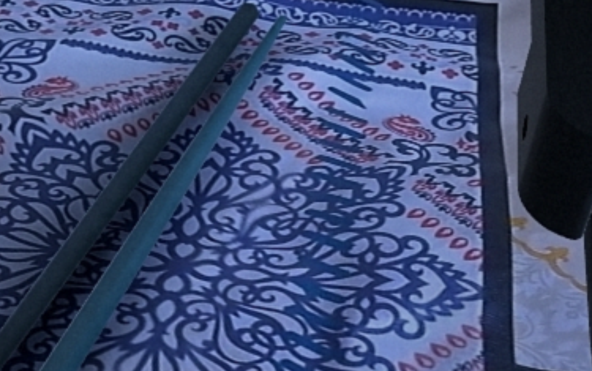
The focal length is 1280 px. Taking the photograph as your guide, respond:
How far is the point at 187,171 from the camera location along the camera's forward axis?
342 millimetres

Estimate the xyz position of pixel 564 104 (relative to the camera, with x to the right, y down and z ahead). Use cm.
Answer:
(2.3, -0.7, 11.0)

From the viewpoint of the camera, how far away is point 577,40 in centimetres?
11.6

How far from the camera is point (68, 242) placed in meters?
0.311

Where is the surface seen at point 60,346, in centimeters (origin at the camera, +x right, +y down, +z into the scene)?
(-5.2, 3.5, 27.8)

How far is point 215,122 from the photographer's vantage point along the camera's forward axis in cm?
36.5

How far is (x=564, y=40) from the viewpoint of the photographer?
0.116m

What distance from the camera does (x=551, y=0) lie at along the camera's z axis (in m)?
0.119

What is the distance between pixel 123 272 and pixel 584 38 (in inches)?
7.92

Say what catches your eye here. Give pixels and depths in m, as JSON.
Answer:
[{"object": "dark green chopstick", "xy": [111, 198], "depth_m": 0.329}]

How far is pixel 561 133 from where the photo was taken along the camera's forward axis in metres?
0.110

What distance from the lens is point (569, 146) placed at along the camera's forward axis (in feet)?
0.361

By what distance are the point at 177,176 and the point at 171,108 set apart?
3.6cm
